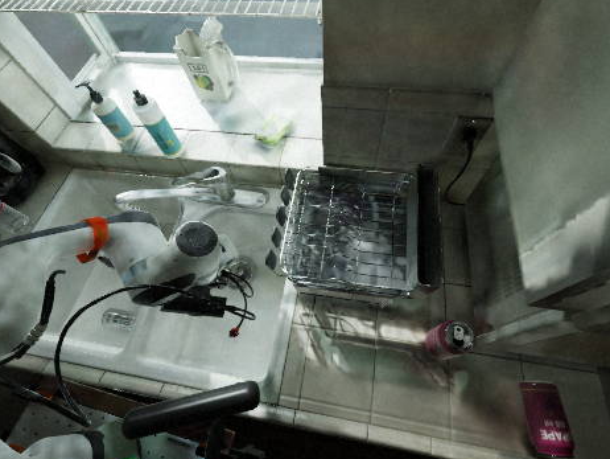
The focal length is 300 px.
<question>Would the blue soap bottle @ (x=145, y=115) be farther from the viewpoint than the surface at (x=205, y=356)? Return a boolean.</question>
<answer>false</answer>
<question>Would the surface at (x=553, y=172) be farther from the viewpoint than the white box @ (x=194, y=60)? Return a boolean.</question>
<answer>false</answer>
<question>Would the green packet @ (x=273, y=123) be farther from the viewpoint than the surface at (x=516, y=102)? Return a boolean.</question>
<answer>true</answer>
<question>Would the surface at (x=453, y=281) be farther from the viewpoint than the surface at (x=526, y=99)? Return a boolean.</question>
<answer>true</answer>
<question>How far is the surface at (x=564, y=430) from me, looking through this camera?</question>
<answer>0.560 meters</answer>
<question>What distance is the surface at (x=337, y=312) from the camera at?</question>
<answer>0.750 meters</answer>
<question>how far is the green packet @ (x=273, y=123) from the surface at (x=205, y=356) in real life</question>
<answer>0.724 meters</answer>
